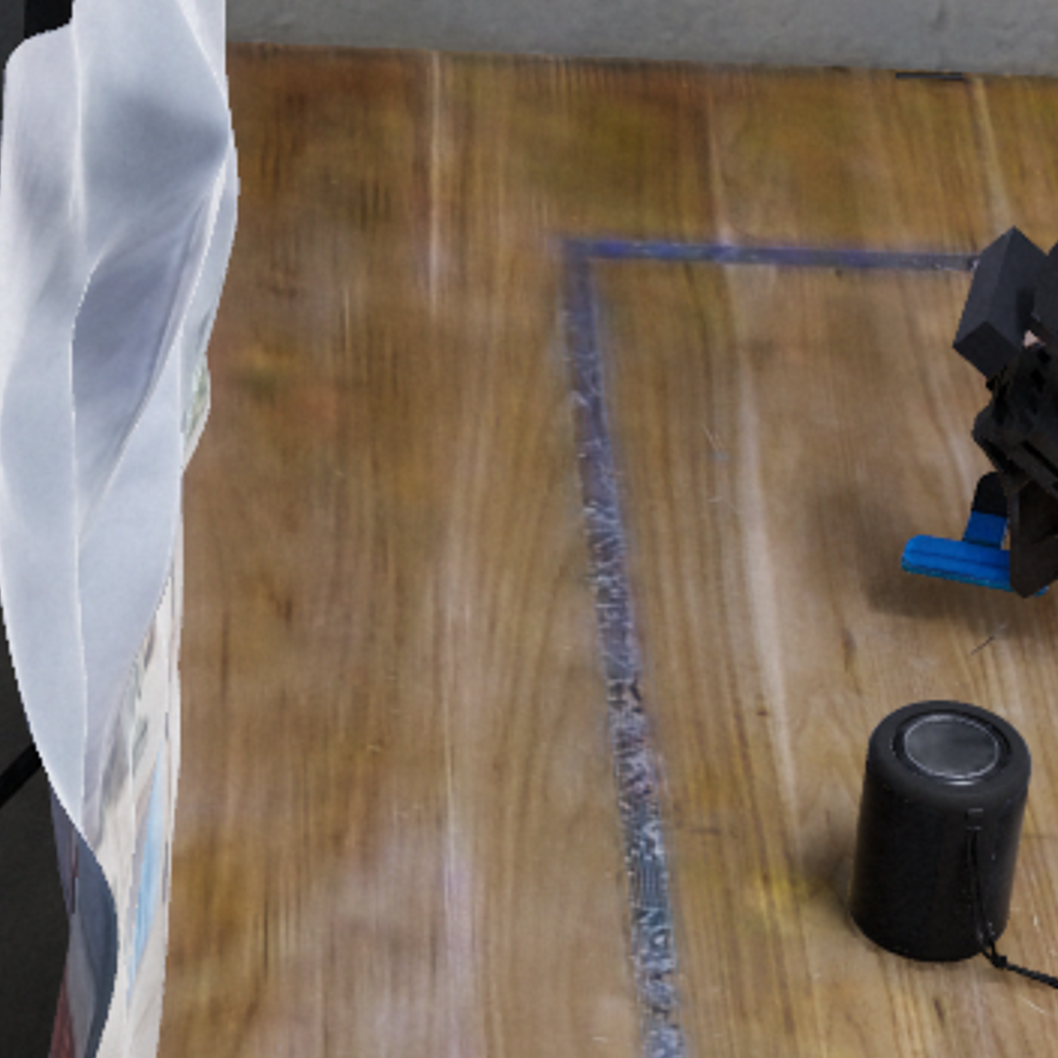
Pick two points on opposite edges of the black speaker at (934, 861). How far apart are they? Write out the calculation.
True span ≈ 12.8 cm
Edges: (921, 961), (957, 700)
Span in the image = sqrt((957 - 921)^2 + (961 - 700)^2) = 263 px
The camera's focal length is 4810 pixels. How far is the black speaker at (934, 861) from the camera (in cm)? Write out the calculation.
Depth = focal length * true span / span in the image = 4810 * 12.8 / 263 = 234.1 cm
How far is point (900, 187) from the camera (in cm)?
296.0
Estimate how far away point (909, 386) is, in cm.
277.9
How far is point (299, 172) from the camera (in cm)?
291.2
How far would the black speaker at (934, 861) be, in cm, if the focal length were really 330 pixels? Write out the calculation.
Depth = focal length * true span / span in the image = 330 * 12.8 / 263 = 16.1 cm
